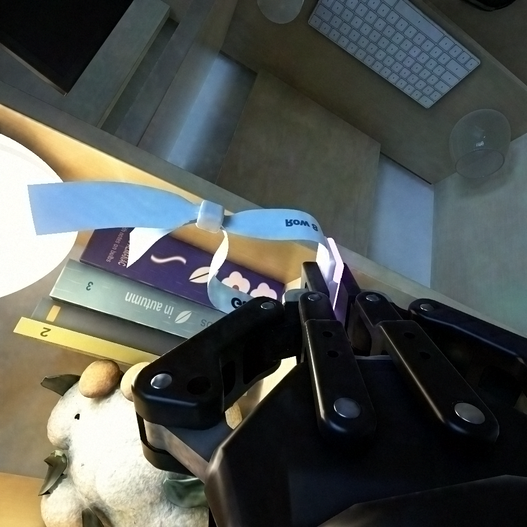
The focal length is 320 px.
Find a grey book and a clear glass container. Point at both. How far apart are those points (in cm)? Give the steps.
Grey book: at (99, 328), depth ≈ 28.2 cm
Clear glass container: at (472, 135), depth ≈ 56.6 cm
Difference in the image plane ≈ 58.6 cm
Depth difference = 56.6 - 28.2 = 28.4 cm
Distance = √(difference in the image plane² + depth difference²) = √(58.6² + 28.4²) = 65.1 cm
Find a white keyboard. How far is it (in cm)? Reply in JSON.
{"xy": [380, 37], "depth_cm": 52.9}
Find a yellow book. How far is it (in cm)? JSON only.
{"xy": [31, 326], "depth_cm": 26.3}
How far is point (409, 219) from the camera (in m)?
0.759
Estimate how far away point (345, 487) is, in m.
0.060
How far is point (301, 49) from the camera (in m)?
0.585
